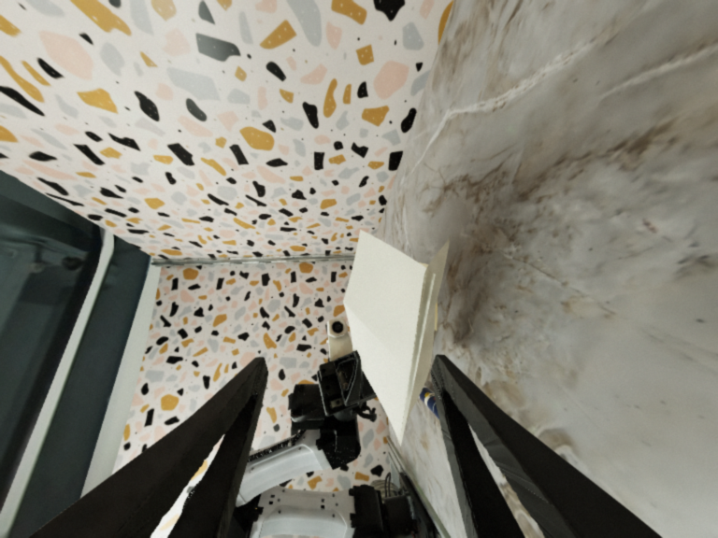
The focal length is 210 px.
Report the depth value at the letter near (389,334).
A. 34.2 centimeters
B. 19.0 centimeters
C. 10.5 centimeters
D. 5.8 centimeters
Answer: B. 19.0 centimeters
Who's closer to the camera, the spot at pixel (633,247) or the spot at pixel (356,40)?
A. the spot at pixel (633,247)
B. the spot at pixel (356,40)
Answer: A. the spot at pixel (633,247)
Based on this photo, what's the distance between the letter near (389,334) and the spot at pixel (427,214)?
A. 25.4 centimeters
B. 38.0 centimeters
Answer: A. 25.4 centimeters
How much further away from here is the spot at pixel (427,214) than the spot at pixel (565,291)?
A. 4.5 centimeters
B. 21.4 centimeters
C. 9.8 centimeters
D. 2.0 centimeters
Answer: B. 21.4 centimeters
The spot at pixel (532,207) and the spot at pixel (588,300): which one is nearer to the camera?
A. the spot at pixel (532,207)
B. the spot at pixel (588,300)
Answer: B. the spot at pixel (588,300)
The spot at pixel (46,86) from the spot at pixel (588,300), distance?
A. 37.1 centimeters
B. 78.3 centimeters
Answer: B. 78.3 centimeters
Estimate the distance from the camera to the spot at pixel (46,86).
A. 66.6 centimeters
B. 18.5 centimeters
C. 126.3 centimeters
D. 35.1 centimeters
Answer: D. 35.1 centimeters
